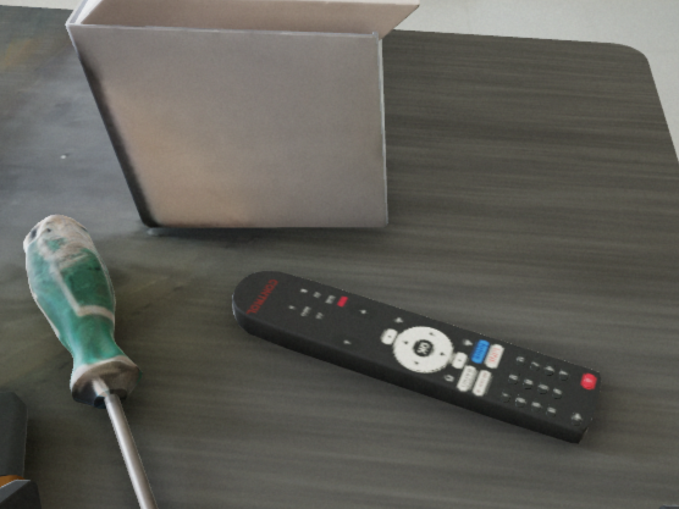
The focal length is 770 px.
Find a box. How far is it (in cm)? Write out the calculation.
Pixel: (319, 161)
Endpoints: (83, 70), (382, 68)
Size in pixels = √((382 - 83)² + (70 - 68)²) = 299 px
Real size ≈ 13.7 cm
Depth = focal length · real size / size in pixels = 770 · 13.7 / 299 = 35.3 cm
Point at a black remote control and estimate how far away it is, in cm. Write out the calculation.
Pixel: (291, 322)
Endpoints: (233, 295), (594, 410)
Size in pixels = √((594 - 233)² + (410 - 295)²) = 379 px
Real size ≈ 17.6 cm
Depth = focal length · real size / size in pixels = 770 · 17.6 / 379 = 35.8 cm
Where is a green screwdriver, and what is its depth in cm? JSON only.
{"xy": [72, 298], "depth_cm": 35.0}
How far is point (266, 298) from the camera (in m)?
0.373
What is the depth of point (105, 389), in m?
0.327
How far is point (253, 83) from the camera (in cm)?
35.9
